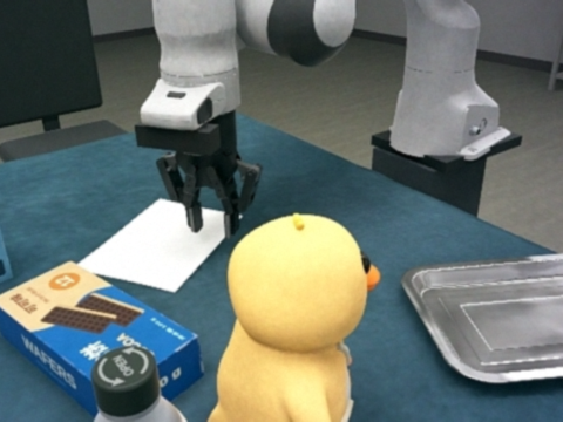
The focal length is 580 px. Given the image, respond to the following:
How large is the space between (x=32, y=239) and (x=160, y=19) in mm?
374

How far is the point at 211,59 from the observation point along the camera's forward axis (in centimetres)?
60.4

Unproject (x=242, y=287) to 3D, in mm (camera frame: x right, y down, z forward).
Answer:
(-26, 51, 383)

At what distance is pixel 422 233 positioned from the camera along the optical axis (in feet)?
2.56

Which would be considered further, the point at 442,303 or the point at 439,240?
the point at 439,240

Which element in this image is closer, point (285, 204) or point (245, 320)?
point (245, 320)

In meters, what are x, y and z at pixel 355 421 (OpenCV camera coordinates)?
(0.063, 0.180, 0.495)

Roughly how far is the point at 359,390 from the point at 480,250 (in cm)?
30.2

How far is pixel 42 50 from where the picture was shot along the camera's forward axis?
6.533 feet

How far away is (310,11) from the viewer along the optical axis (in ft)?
1.85

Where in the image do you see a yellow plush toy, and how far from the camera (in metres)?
(264, 361), 0.395 metres

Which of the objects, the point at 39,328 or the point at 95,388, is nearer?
the point at 95,388

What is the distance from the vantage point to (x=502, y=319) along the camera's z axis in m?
0.61

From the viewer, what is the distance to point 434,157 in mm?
972

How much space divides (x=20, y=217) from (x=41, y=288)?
11.56 inches

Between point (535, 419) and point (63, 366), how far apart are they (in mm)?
408

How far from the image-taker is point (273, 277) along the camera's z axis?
37.2 centimetres

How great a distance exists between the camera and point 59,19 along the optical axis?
1988 millimetres
